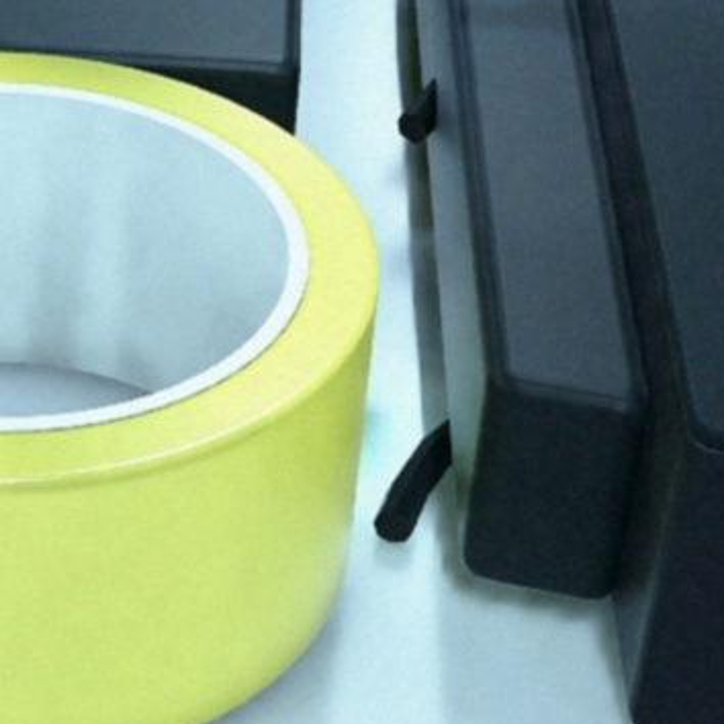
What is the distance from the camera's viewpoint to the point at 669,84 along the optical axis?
0.381m

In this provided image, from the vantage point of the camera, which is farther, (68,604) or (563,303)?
(563,303)

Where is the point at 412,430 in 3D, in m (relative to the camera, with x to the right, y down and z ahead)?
(0.008, 0.010, 0.397)

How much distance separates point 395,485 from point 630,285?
0.149 feet

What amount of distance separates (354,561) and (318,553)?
28 millimetres

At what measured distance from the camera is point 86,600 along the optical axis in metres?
0.316

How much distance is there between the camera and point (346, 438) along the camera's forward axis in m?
0.340

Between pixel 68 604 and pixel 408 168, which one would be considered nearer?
pixel 68 604

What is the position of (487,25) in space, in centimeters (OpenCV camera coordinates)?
(2.0, -5.4, 41.6)

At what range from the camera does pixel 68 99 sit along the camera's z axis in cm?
37.3

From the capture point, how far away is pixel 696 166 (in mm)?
363

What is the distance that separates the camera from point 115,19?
41.8 cm

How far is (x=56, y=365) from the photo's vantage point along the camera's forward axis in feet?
1.316

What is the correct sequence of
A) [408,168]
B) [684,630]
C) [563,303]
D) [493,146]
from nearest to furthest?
[684,630] < [563,303] < [493,146] < [408,168]

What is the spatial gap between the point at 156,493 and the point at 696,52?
0.412ft

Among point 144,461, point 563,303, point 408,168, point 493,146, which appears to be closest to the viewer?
point 144,461

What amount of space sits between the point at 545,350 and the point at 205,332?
0.201 ft

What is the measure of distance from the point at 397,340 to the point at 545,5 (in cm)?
6.0

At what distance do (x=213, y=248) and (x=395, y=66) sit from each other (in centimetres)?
12.2

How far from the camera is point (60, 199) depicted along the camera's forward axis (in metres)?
0.383

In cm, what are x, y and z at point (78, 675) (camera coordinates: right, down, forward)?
(-3.5, 3.9, 32.3)

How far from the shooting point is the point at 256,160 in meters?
0.364

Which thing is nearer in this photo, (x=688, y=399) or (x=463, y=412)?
(x=688, y=399)
